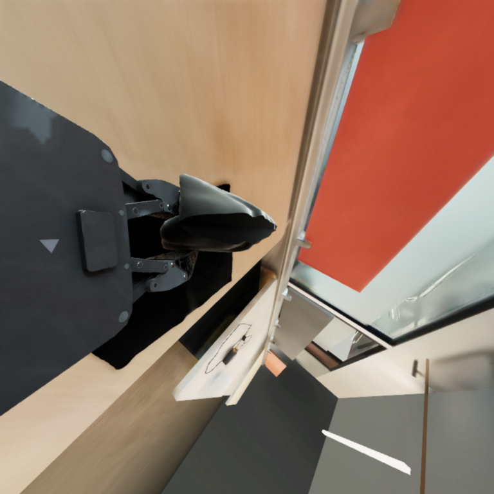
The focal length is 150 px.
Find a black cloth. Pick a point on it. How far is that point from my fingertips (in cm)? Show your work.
Where the fingertips would meet: at (192, 234), depth ≈ 19.8 cm
Black cloth: at (205, 206), depth ≈ 12.6 cm
Ahead = object depth − fingertip depth = 12.6 − 19.8 = -7.2 cm
Right of the fingertips ≈ 3.4 cm
Down from the fingertips ≈ -1.8 cm
Distance = √(ahead² + right² + down²) = √((-7.2)² + 3.4² + (-1.8)²) = 8.2 cm
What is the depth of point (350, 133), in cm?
41.9
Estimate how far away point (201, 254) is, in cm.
33.8
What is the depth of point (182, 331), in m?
0.426
